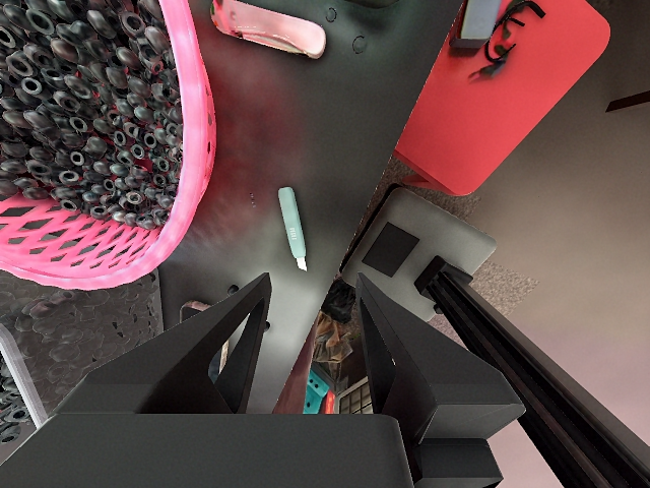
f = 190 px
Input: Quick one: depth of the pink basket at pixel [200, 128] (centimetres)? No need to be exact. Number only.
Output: 12
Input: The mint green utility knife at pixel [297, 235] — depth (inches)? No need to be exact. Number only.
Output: 9
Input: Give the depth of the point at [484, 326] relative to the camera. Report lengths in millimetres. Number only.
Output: 467
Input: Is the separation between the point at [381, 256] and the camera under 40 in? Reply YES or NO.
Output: YES
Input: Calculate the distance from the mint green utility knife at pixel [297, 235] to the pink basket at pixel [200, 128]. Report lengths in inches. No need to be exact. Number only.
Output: 5
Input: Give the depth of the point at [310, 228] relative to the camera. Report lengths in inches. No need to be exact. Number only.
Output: 9
